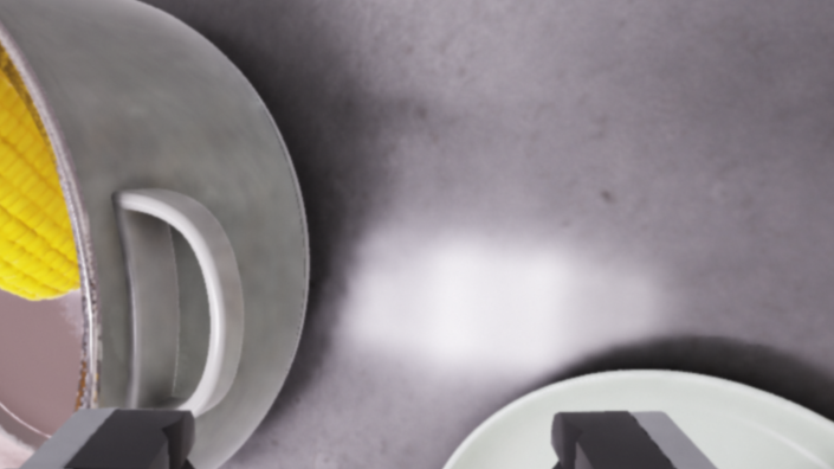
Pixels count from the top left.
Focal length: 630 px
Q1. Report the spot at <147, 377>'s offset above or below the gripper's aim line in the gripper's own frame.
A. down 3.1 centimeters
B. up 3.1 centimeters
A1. A

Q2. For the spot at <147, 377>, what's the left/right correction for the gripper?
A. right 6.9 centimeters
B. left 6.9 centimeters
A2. B

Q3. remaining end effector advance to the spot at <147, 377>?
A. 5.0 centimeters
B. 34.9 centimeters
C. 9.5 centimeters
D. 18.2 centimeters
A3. C

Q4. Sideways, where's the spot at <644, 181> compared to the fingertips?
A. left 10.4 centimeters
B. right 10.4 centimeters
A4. B

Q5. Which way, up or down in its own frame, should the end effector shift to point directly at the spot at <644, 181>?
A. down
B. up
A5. B

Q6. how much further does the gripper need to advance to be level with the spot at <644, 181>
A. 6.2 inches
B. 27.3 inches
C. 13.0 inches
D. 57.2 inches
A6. A

